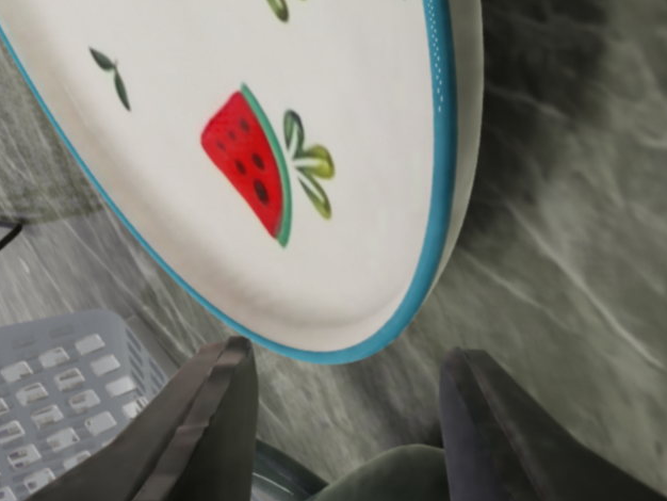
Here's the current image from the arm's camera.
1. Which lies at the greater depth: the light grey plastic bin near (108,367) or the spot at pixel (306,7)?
the light grey plastic bin near (108,367)
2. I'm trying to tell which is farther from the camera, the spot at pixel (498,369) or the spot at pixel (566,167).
the spot at pixel (566,167)
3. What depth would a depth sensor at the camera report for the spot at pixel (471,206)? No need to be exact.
0.21 m
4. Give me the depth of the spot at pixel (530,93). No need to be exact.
0.18 m
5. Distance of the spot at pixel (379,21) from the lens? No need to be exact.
0.19 m
